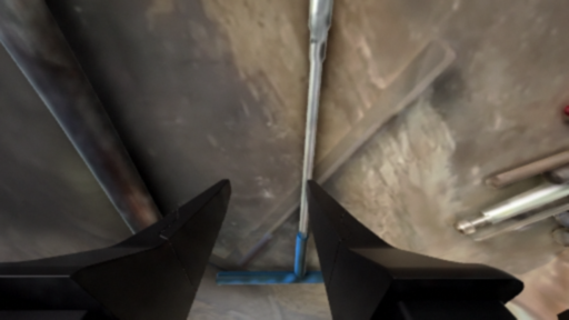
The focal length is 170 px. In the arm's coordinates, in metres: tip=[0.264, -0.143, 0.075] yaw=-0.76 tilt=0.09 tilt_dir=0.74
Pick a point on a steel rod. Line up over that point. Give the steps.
Steel rod: at (317, 26)
Going straight down, the gripper lands at: (272, 158)
Error right in the image ~ 0.031 m
Error up in the image ~ 0.093 m
Image right, in the arm's axes = (cos(yaw), sin(yaw)) = (cos(-0.76), sin(-0.76)) = (0.725, -0.689)
Image up, in the arm's axes = (-sin(yaw), cos(yaw)) = (0.689, 0.725)
Move = error right * image right + error up * image up = 0.031 * (0.725, -0.689) + 0.093 * (0.689, 0.725) = (0.087, 0.046) m
Goal = tip + move = (0.264, -0.143) + (0.087, 0.046) = (0.351, -0.097) m
Length of the move = sqrt(0.087**2 + 0.046**2) = 0.098 m
Lined up before the move (within 0.02 m)? 0.098 >= 0.02, so no
